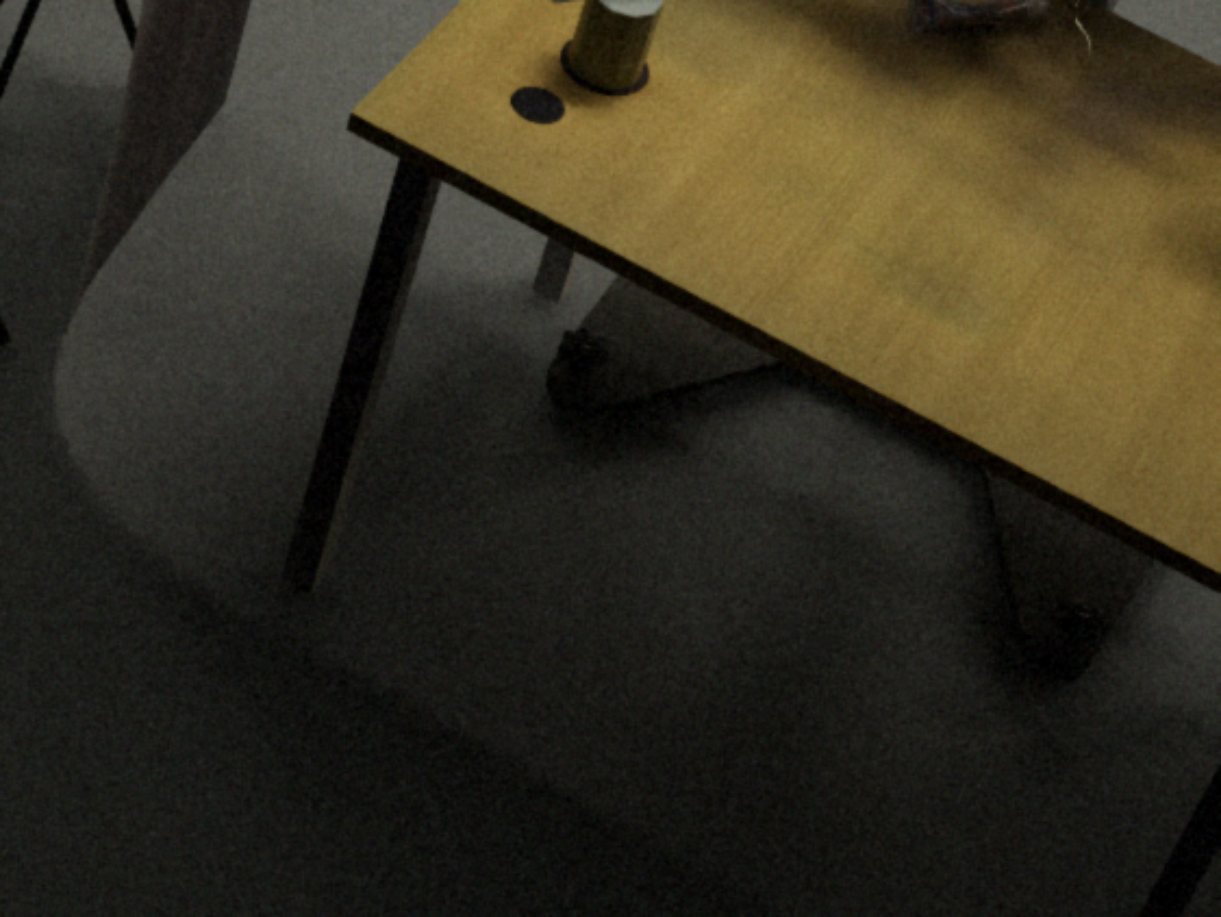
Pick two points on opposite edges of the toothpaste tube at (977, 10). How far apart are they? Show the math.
Real span ≈ 14.2 cm
Opposite edges: (910, 10), (1029, 10)
Span in pixels = 1029 - 910 = 119 px
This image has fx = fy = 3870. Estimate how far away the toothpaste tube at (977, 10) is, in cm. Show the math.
Depth = focal length × real span / span in pixels = 3870 × 14.2 / 119 = 461.8 cm
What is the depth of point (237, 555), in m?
4.605
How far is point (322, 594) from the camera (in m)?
4.590
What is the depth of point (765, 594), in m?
4.762
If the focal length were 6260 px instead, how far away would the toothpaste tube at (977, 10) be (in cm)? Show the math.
Depth = focal length × real span / span in pixels = 6260 × 14.2 / 119 = 747.0 cm
